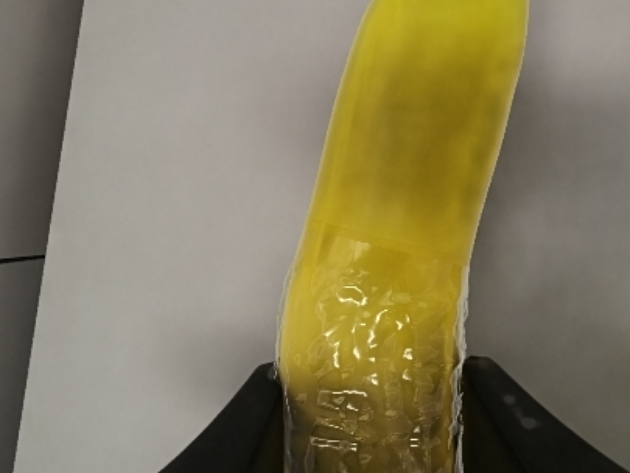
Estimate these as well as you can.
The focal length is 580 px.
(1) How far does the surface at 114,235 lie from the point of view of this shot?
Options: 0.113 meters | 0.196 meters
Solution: 0.196 meters
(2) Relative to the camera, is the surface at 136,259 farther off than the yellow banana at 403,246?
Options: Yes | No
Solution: Yes
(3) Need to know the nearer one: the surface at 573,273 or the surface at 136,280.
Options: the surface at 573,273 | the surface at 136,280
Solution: the surface at 573,273
